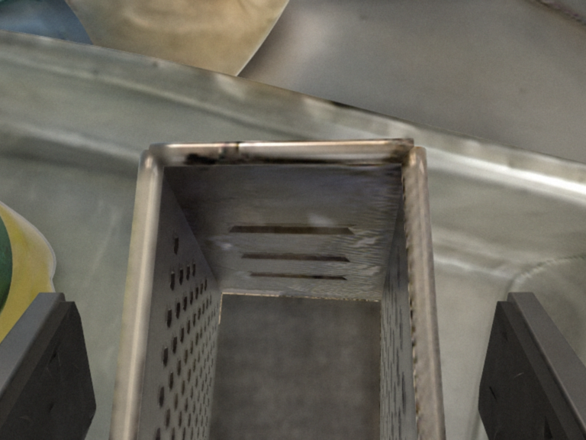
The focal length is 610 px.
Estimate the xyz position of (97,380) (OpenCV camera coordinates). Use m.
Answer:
(-0.072, 0.059, 0.226)

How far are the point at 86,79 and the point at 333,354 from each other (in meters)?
0.130

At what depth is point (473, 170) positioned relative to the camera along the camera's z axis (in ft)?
0.614

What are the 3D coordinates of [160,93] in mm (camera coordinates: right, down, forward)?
(-43, -41, 197)

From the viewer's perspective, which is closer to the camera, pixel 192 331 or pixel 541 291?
pixel 192 331

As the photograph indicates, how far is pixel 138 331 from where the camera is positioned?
77 mm

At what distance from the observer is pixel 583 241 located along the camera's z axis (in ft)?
0.660

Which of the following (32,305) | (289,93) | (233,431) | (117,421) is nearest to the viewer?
(117,421)

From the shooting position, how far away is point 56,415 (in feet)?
0.293

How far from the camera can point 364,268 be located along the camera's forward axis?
0.166m

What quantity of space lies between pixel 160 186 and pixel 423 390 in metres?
0.044

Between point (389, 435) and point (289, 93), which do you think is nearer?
point (389, 435)

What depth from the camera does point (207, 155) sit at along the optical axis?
3.27 inches

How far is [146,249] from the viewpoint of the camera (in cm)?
8.0

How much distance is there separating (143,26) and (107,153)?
2.12 inches

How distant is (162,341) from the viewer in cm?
9.7

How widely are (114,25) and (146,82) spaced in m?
0.042
